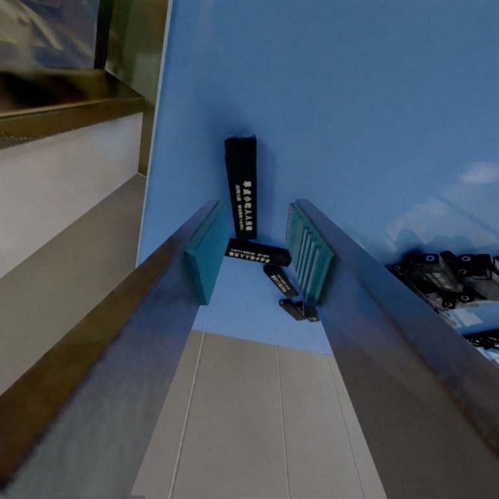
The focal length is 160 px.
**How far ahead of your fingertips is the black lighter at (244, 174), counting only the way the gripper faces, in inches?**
Looks like 1.3 in.

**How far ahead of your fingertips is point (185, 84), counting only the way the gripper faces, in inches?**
Looks like 1.4 in.

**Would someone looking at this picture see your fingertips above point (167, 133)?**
No.

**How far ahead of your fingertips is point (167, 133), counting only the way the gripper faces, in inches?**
Looks like 1.6 in.

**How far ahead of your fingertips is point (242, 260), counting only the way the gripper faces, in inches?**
Looks like 2.8 in.

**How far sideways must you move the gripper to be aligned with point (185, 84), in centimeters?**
About 3.9 cm to the left, I think.

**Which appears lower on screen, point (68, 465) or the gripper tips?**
In the photo, point (68, 465) appears lower than the gripper tips.

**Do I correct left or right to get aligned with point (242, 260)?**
The answer is left.

